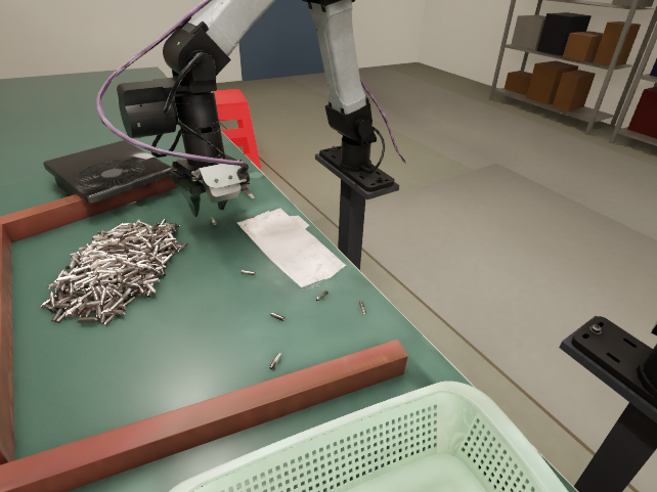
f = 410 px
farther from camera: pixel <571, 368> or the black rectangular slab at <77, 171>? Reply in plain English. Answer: The more distant is pixel <571, 368>.
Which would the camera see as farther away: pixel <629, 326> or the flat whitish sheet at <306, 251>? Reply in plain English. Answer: Pixel <629, 326> is further.
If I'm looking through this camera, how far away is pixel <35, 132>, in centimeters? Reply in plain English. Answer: Roughly 102.5 cm.
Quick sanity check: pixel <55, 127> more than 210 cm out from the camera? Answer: no
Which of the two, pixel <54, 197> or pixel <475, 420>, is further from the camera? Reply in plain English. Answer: Pixel <54, 197>, I'd say.
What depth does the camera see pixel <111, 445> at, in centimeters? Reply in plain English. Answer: Maybe 39.6 cm.
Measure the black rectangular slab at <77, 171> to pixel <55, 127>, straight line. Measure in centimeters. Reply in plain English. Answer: My estimate is 41.6 cm.
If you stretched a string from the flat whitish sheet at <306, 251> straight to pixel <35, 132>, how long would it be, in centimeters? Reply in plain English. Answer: It's about 82.6 cm.
